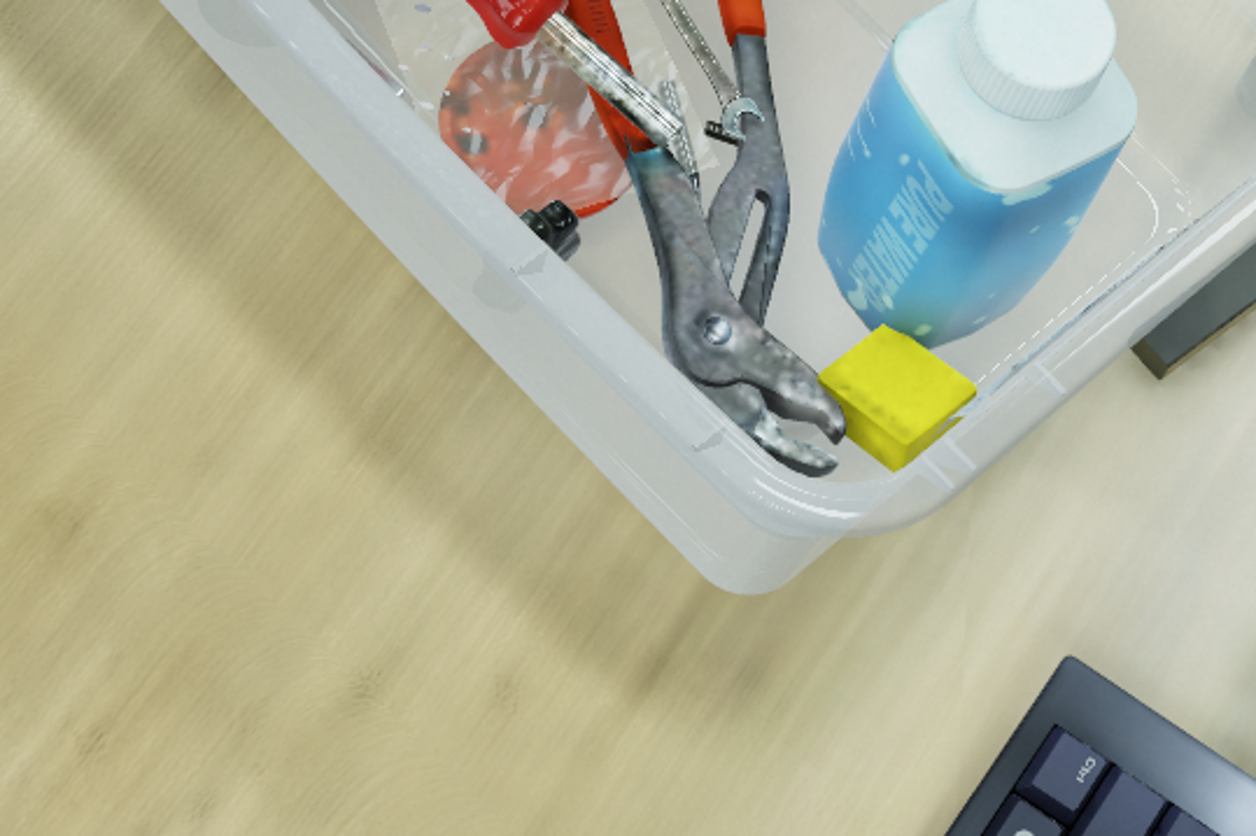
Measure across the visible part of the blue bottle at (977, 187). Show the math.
True size ≈ 7.2 cm
Endpoints: (852, 123), (1071, 236)
Size in the image = sqrt((1071 - 852)^2 + (236 - 123)^2) = 246 px
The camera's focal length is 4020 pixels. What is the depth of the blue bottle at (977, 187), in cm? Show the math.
Distance = focal length * true size / size in the image = 4020 * 7.2 / 246 = 117.7 cm
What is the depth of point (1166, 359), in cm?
120.4
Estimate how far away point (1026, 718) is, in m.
1.09
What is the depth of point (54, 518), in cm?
110.4
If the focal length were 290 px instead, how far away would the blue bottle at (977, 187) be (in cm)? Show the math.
Distance = focal length * true size / size in the image = 290 * 7.2 / 246 = 8.5 cm
